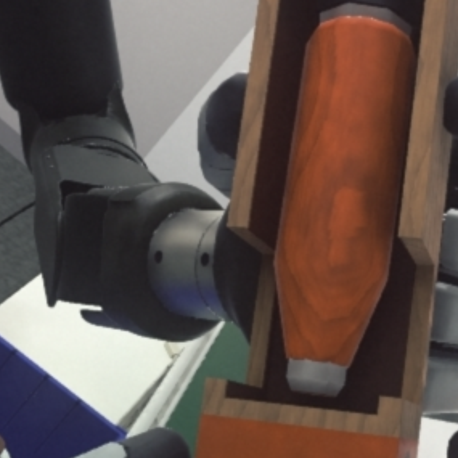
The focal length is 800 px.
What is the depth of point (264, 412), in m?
0.170
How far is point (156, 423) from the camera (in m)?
0.810
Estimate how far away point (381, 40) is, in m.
0.180
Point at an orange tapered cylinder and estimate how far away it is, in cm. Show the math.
Position in the image: (370, 110)
Opposite edges: (289, 163), (401, 177)
Apparent size = √((401 − 289)² + (177 − 163)²) = 113 px
Physical size ≈ 2.6 cm
Depth = focal length × physical size / apparent size = 800 × 2.6 / 113 = 18.4 cm
